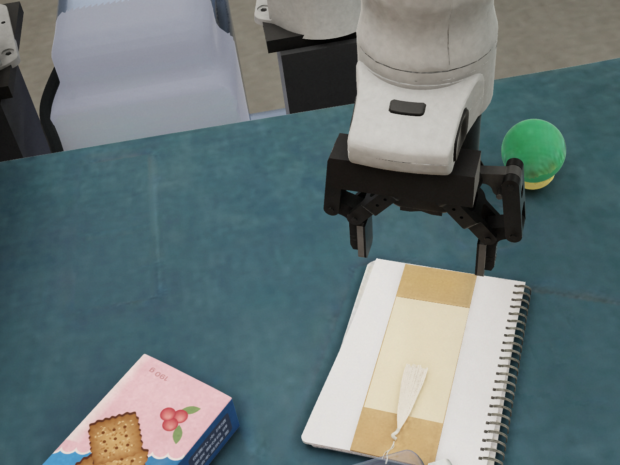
Determine whether the spot at (531, 237) is positioned farther from the camera than the spot at (33, 134).
No.

Determine whether the spot at (557, 212) is positioned farther from the camera than the spot at (598, 451).
Yes.

Determine whether the spot at (192, 168) is positioned farther from the camera than the spot at (297, 317).
Yes.

Estimate the true distance between the green ball at (538, 134) and the white spiral notebook at (499, 309). Answer in cm.
18.7 centimeters.

Measure how far the spot at (297, 317) and the spot at (531, 237) are from each other. Answer in cm.
24.8 centimeters.

Checking: how far is the green ball at (538, 134) from my camera right now? Answer in cm.
92.5 centimeters.

